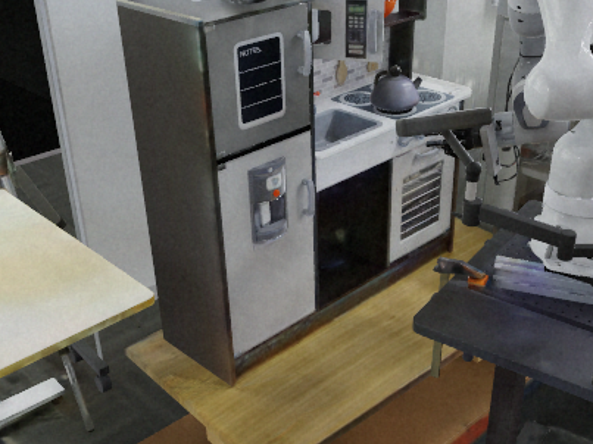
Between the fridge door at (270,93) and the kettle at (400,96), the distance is 0.5 m.
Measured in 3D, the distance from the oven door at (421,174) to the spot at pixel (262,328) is 0.7 m.
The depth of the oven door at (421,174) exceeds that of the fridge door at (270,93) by 0.5 m.
